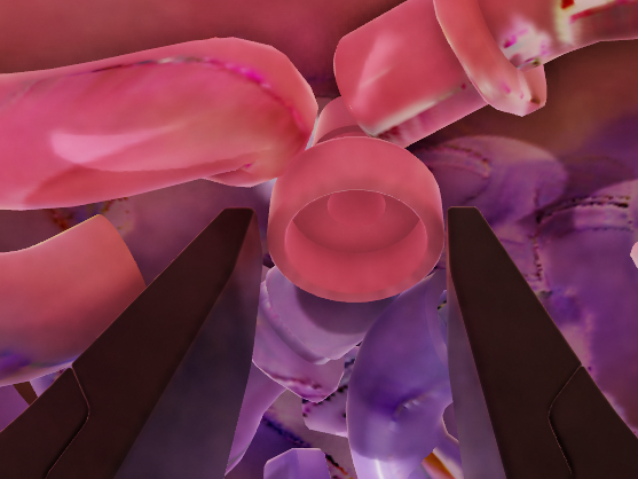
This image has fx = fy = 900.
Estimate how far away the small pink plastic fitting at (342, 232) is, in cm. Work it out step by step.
Physical size ≈ 2.5 cm
Endpoints: (299, 287), (408, 151)
Apparent size = √((408 - 299)² + (287 - 151)²) = 174 px
Depth = focal length × physical size / apparent size = 900 × 2.5 / 174 = 12.9 cm
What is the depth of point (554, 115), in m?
0.148
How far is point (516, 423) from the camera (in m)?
0.084
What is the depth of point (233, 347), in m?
0.110
